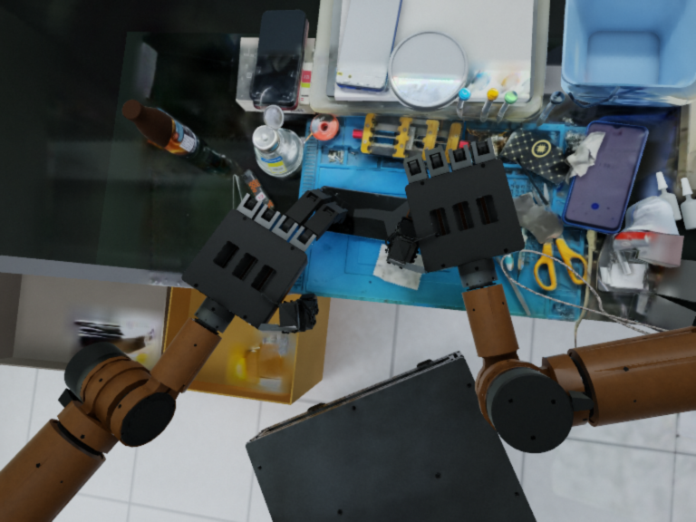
> How far is the black phone @ (271, 67) to the crumpled white plastic bag @ (650, 210) (centimeters)?
59.7
> Camera distance of the blue cased mobile phone @ (608, 200) (centimeters)?
70.0
> Need the closer of the crumpled white plastic bag @ (650, 210) and pixel (671, 354) to the camera.
pixel (671, 354)
> What's the camera's distance to the black phone @ (271, 67) (centimeters)?
75.9
> For this image, determine the depth of the orange-red spool @ (324, 128). Answer in centimeters.
79.3
